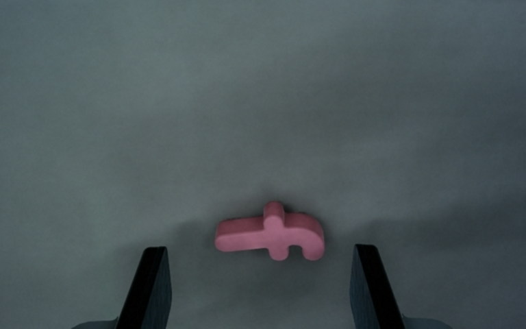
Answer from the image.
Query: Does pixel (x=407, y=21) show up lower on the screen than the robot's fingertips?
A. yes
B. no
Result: B.
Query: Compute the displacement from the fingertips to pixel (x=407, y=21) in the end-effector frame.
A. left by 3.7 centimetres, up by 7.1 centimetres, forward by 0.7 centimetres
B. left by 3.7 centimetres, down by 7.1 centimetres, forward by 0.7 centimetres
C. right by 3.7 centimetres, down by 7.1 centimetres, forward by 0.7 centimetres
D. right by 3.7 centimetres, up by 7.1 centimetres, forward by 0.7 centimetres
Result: D.
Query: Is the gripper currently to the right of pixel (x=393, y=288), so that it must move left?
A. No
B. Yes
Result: A.
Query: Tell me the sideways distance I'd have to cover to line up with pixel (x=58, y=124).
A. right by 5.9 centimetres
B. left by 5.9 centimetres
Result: B.
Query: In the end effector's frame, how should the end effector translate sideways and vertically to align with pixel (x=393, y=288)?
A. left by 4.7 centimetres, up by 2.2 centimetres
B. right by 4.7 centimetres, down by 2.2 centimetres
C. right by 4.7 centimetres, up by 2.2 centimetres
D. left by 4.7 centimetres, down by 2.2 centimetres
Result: B.
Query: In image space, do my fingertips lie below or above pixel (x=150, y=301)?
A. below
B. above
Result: B.
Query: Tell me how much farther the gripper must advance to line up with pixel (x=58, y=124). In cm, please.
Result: 1.2 centimetres
